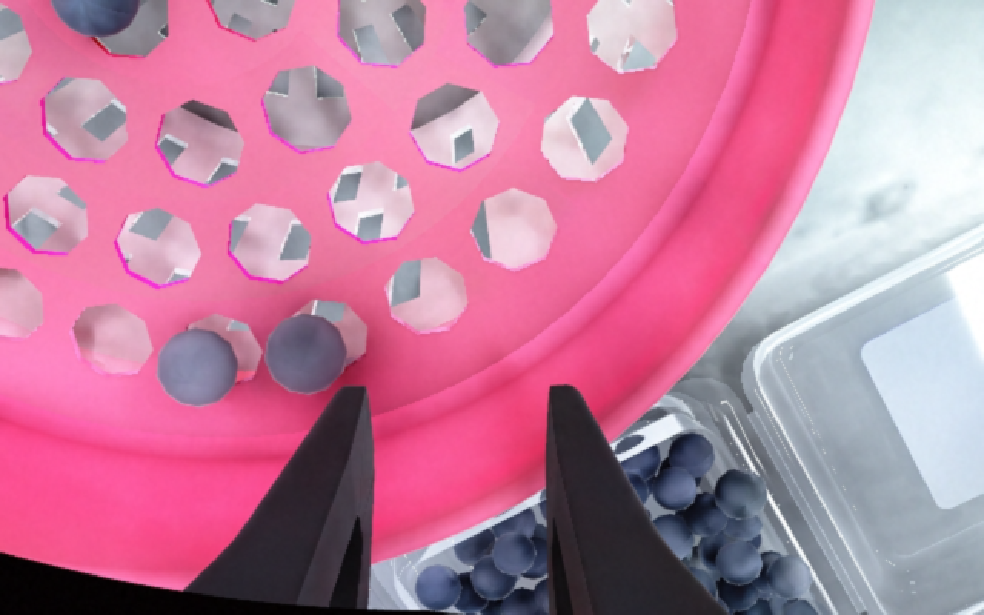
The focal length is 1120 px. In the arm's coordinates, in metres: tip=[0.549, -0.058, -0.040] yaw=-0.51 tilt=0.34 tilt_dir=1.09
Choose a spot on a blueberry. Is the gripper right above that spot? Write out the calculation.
Blueberry: pixel (196, 354)
Where the gripper would land: (472, 257)
Offset right in the picture ~ -0.045 m
Offset up in the picture ~ -0.012 m
Picture right, in the arm's axes = (cos(yaw), sin(yaw)) = (cos(-0.51), sin(-0.51)) = (0.873, -0.488)
Picture up, in the arm's axes = (-sin(yaw), cos(yaw)) = (0.488, 0.873)
Move = offset right * picture right + offset up * picture up = -0.045 * (0.873, -0.488) + (-0.012) * (0.488, 0.873) = (-0.045, 0.011) m
Target = tip + move = (0.549, -0.058) + (-0.045, 0.011) = (0.504, -0.047) m
Distance to move = sqrt((-0.045)**2 + 0.011**2) = 0.046 m
Lined up (within 0.02 m)? 0.046 >= 0.02, so no
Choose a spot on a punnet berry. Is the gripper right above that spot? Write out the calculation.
Punnet berry: pixel (680, 486)
Where the gripper would land: (472, 257)
Offset right in the picture ~ 0.055 m
Offset up in the picture ~ -0.104 m
Picture right, in the arm's axes = (cos(yaw), sin(yaw)) = (cos(-0.51), sin(-0.51)) = (0.873, -0.488)
Picture up, in the arm's axes = (-sin(yaw), cos(yaw)) = (0.488, 0.873)
Move = offset right * picture right + offset up * picture up = 0.055 * (0.873, -0.488) + (-0.104) * (0.488, 0.873) = (-0.003, -0.118) m
Target = tip + move = (0.549, -0.058) + (-0.003, -0.118) = (0.546, -0.176) m
Distance to move = sqrt((-0.003)**2 + (-0.118)**2) = 0.118 m
Lined up (within 0.02 m)? 0.118 >= 0.02, so no
